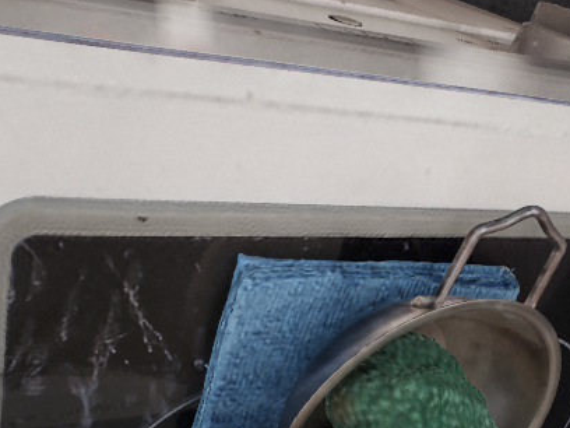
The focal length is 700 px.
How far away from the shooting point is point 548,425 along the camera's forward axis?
30.8cm

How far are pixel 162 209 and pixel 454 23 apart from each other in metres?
0.210

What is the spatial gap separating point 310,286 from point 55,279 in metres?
0.068

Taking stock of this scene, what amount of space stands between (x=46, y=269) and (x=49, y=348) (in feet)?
0.080

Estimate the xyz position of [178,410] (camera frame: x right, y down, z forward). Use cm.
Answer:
(-3.2, 5.9, 20.8)

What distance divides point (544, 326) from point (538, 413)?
1.58 inches

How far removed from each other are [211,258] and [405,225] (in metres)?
0.062

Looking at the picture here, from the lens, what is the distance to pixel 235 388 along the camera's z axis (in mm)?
202

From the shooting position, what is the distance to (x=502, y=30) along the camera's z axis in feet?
1.151

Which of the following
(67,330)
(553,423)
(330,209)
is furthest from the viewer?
(553,423)

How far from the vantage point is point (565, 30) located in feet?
0.953

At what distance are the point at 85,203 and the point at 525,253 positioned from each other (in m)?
0.152

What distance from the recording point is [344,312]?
20.6cm

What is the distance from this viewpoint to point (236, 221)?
0.605ft

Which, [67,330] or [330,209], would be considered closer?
[67,330]

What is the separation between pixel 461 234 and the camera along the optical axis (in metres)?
0.224

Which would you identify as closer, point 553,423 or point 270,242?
point 270,242

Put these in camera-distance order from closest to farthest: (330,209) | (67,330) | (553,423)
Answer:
(67,330) → (330,209) → (553,423)

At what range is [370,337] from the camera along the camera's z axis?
179 mm

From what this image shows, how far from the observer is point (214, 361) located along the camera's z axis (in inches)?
7.87

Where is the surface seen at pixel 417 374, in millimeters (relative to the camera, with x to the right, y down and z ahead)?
(36, 44, 192)

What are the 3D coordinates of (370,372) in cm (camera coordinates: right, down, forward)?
(2.4, 4.4, 19.3)
